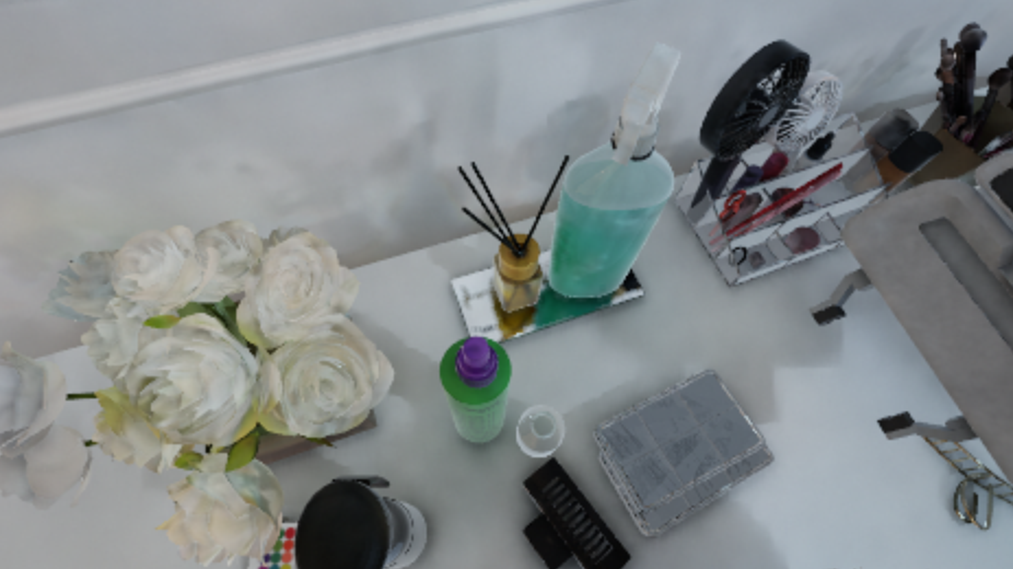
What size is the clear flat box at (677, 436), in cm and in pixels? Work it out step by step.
True size: about 12.8 cm
Edges: (615, 473), (738, 402)
Size in pixels = sqrt((738 - 615)^2 + (473 - 402)^2) = 142 px
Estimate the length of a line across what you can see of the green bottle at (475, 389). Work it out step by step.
True size: about 4.1 cm
Edges: (444, 389), (509, 389)
Size in pixels = 509 - 444 = 65 px
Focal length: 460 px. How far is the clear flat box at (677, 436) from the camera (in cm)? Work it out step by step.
Depth = focal length * true size / size in pixels = 460 * 12.8 / 142 = 41.5 cm
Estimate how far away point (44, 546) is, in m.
0.388
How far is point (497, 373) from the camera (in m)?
0.289
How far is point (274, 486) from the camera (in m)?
0.303
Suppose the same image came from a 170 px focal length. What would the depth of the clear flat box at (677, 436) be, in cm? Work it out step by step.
Depth = focal length * true size / size in pixels = 170 * 12.8 / 142 = 15.3 cm
